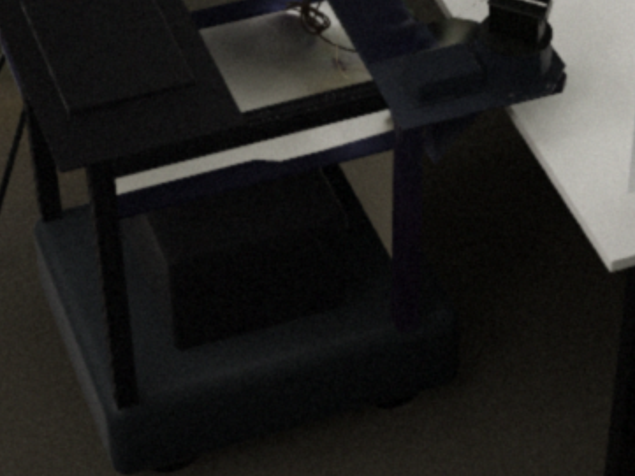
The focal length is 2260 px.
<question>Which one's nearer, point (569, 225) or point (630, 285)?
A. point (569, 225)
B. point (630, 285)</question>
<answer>B.</answer>
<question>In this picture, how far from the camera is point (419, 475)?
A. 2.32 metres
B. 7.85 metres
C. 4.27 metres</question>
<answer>C.</answer>
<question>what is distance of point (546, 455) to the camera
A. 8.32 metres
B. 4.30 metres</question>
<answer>B.</answer>
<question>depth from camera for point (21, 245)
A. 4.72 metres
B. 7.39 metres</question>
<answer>A.</answer>
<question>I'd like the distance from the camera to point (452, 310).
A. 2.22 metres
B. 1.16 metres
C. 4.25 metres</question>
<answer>C.</answer>
